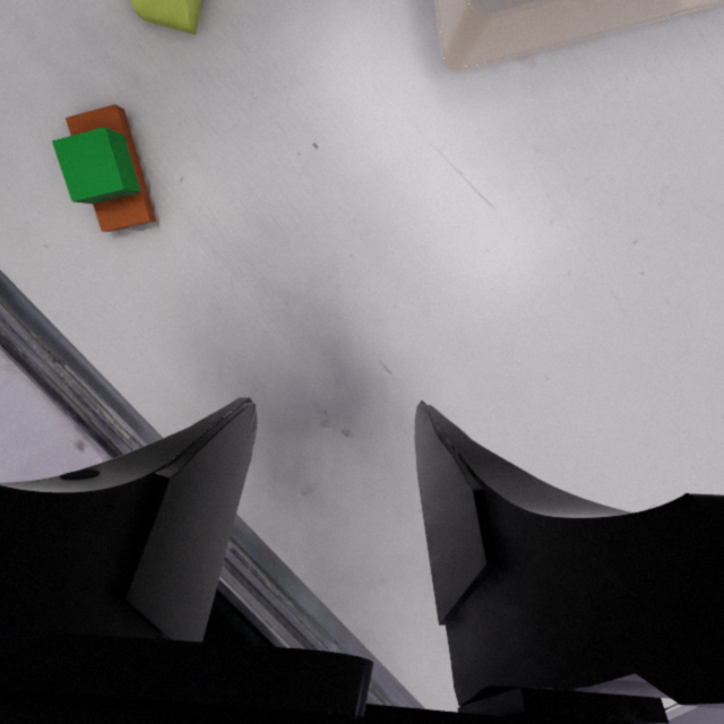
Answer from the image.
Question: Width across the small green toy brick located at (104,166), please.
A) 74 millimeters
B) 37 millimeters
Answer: B) 37 millimeters

